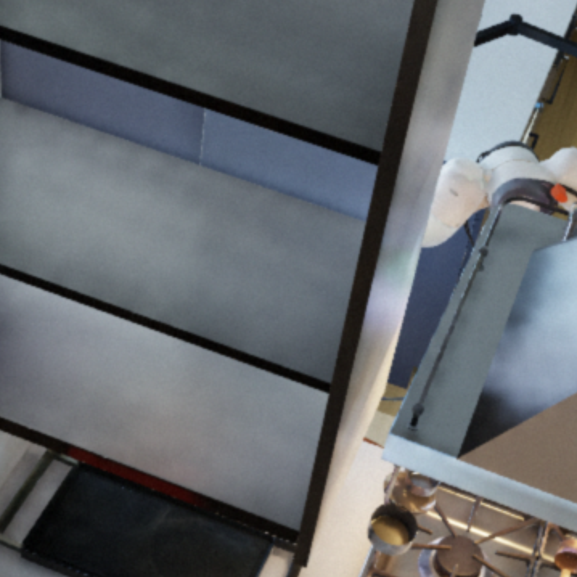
what is distance of the point at (486,188) to the camera
Approx. 2.40 m
How far away does the point at (449,272) sit from the point where this was shot?
Approx. 3.49 m
Camera-to-point at (145,134) range?
Approx. 1.74 m
How far into the scene is the point at (105,100), counting from the camera?
Approx. 1.73 m
